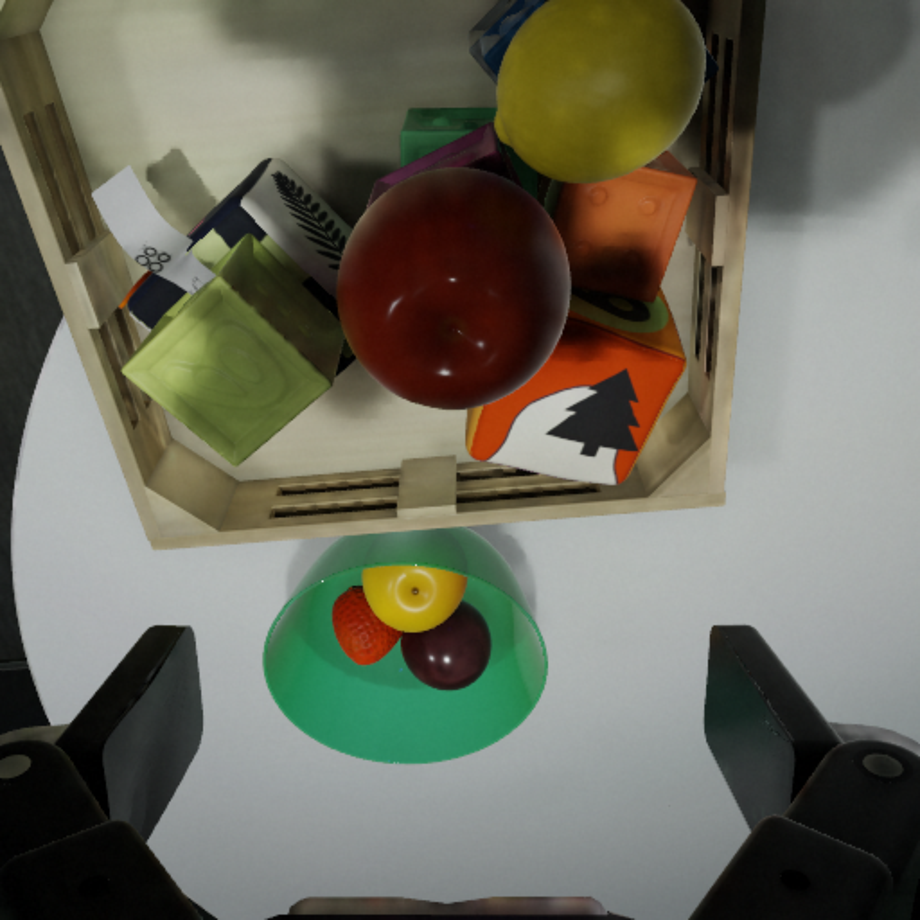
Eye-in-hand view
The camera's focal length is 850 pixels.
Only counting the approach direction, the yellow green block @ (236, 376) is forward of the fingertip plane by 16.0cm.
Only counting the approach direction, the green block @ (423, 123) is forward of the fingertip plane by 25.0cm.
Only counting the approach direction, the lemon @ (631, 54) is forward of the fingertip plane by 10.2cm.
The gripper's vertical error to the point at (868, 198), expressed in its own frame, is 9.0cm up.
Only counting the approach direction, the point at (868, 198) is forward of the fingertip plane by 28.1cm.
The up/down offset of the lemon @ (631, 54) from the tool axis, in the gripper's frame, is 11.9cm up.
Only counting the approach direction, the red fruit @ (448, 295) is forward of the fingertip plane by 10.6cm.
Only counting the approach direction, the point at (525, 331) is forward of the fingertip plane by 11.2cm.
